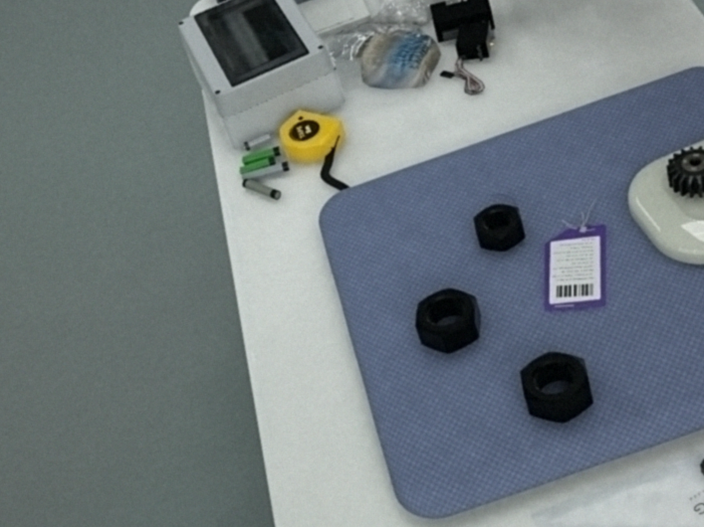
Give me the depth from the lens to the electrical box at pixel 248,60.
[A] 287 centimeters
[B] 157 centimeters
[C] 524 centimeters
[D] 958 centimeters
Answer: B
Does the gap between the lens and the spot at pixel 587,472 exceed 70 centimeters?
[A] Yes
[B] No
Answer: A
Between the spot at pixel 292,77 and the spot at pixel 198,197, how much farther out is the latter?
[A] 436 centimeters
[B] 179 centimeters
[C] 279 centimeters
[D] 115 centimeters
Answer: D
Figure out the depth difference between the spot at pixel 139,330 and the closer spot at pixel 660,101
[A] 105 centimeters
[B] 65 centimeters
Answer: A
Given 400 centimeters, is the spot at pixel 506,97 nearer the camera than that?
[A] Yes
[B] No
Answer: A
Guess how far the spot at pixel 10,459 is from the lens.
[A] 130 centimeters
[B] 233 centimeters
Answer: B
